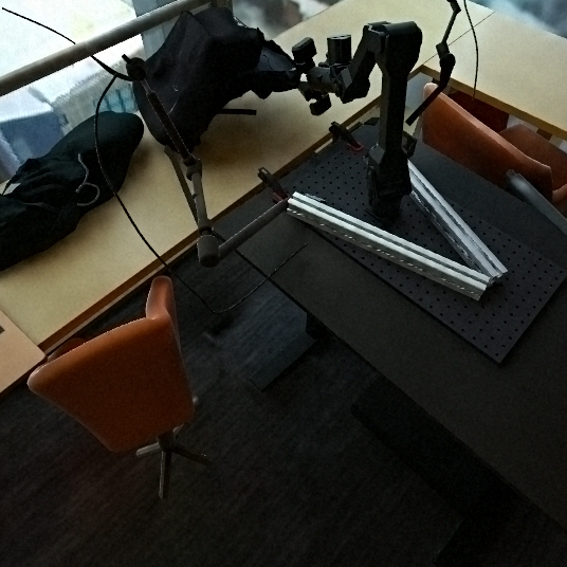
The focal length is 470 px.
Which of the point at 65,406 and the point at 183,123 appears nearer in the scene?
the point at 65,406

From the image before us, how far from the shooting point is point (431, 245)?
1.046 metres

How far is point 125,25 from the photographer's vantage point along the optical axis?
126.5 centimetres

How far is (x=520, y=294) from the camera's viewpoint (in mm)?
974

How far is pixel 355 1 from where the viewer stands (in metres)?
1.744

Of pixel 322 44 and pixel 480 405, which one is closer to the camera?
pixel 480 405

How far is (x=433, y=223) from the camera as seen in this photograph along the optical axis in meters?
1.083

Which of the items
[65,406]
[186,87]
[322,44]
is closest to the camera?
[65,406]

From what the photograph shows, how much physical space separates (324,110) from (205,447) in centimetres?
110.0

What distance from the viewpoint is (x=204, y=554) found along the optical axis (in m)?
1.389

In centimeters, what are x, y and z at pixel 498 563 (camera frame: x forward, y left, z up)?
(136.5, -62.6, -81.2)

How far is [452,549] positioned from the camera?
1364 millimetres

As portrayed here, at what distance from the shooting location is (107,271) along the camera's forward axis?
3.391 ft

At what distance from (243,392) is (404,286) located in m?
0.869

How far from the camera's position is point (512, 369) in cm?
89.3

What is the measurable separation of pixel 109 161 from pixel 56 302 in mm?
378

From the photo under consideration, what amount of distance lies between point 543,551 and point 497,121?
1499 millimetres

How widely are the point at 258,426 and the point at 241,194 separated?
819 mm

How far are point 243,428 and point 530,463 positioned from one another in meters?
0.985

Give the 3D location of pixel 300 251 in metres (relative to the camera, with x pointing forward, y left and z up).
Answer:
(1.051, -0.040, 0.072)

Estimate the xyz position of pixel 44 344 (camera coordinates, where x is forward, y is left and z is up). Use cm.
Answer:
(94.6, 46.1, -11.7)

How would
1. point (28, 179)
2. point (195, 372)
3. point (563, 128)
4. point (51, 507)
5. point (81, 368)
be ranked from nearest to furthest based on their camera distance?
point (81, 368)
point (28, 179)
point (563, 128)
point (51, 507)
point (195, 372)

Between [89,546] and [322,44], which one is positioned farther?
[322,44]
